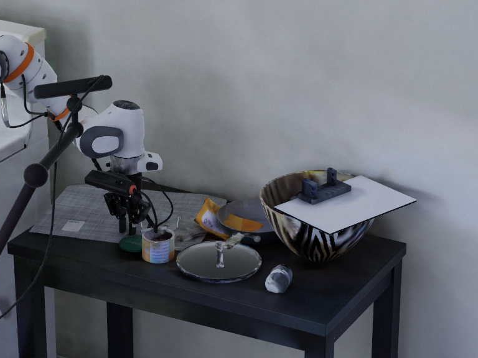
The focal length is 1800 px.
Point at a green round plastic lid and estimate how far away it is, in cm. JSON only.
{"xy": [131, 245], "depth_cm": 455.7}
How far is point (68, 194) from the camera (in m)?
4.845
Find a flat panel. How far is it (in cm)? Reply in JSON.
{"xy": [360, 196], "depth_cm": 448.6}
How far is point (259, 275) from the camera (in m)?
4.441
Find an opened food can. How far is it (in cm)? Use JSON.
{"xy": [150, 249], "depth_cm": 447.5}
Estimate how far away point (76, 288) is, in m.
4.547
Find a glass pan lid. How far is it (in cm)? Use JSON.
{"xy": [206, 258], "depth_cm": 446.0}
